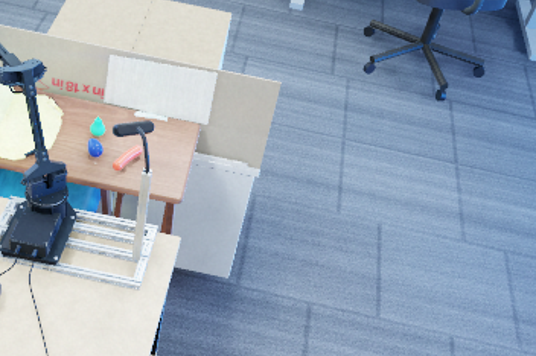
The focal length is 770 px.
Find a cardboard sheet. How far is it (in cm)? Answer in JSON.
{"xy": [235, 133], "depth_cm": 224.8}
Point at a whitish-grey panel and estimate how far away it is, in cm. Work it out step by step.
Pixel: (149, 92)
Endpoints: (106, 78), (211, 98)
Apparent size = √((211 − 106)² + (98 − 78)²) = 107 px
Real size ≈ 30.4 cm
Depth = focal length × real size / apparent size = 770 × 30.4 / 107 = 218.8 cm
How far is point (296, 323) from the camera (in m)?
2.619
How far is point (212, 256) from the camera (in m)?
2.583
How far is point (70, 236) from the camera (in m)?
1.911
